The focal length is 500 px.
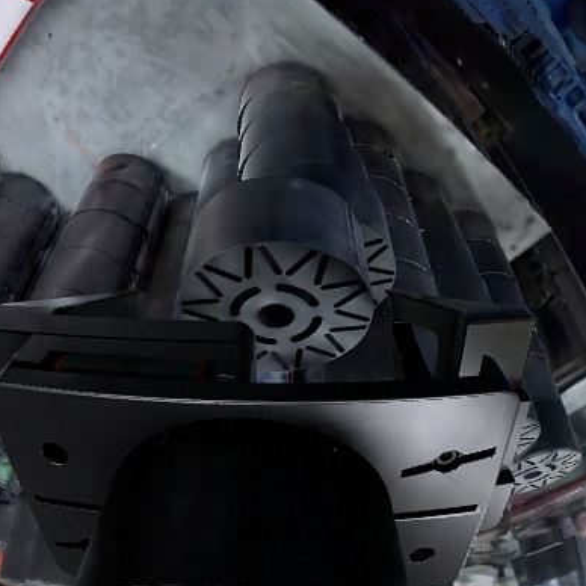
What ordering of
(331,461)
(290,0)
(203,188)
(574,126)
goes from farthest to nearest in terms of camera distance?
(574,126), (203,188), (290,0), (331,461)

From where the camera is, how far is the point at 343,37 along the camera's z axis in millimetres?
341

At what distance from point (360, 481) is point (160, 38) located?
363 mm

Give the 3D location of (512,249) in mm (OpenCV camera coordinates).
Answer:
(228, -40, 488)

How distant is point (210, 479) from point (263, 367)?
0.482ft

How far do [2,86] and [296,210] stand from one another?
34.6cm

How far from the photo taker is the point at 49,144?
407mm

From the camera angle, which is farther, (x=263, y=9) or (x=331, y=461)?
(x=263, y=9)

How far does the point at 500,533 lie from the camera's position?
0.778 feet

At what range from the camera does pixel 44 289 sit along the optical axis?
0.31 meters

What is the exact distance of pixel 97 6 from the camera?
0.32 m

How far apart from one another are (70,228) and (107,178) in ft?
0.20

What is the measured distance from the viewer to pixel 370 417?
85mm

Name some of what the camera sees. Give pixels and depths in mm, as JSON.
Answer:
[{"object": "rotor core", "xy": [293, 290], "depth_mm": 185}]

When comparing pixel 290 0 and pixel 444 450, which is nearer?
pixel 444 450

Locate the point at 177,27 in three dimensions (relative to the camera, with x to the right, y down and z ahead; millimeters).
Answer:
(-88, -199, 336)

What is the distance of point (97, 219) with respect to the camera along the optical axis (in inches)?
13.96

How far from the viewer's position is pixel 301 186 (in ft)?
0.62
